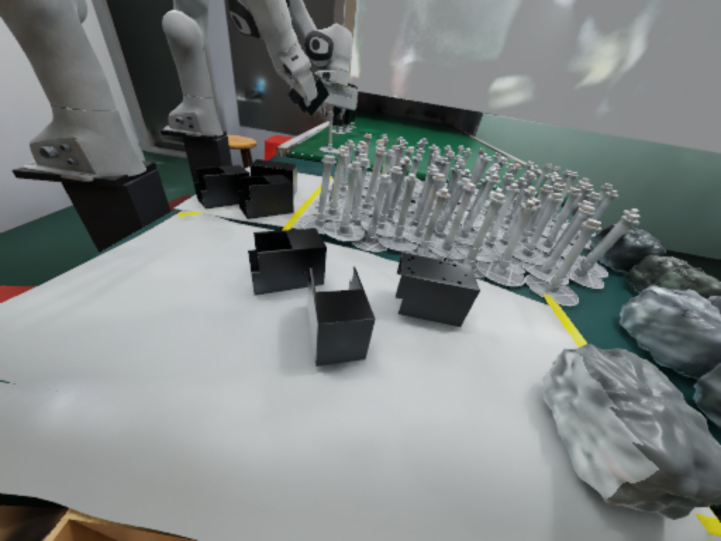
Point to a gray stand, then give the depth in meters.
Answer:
(354,234), 0.564 meters

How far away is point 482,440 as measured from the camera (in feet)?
0.840

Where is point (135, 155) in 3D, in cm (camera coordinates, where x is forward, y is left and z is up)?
(65.7, 58.2, 29.7)

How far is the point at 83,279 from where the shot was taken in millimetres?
360

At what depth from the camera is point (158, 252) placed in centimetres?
43.1

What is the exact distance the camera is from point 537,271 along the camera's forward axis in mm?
552

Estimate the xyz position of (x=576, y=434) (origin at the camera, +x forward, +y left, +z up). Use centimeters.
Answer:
(24.9, -21.2, -16.1)

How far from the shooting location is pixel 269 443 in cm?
23.6

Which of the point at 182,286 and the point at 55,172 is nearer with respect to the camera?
the point at 182,286

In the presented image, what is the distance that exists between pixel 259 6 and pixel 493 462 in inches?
37.94

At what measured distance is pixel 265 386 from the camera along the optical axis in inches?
10.58

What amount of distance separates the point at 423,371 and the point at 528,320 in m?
0.232

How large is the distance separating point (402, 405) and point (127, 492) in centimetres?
25.9

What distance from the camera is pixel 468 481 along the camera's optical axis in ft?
0.772

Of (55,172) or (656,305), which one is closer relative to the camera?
(656,305)

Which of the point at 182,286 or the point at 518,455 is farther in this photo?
the point at 182,286

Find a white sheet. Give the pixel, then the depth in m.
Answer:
[303,189], 0.765 m

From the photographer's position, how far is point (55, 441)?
233 millimetres

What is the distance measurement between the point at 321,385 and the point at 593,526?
10.74 inches

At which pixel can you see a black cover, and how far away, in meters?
(344, 324), 0.266 meters
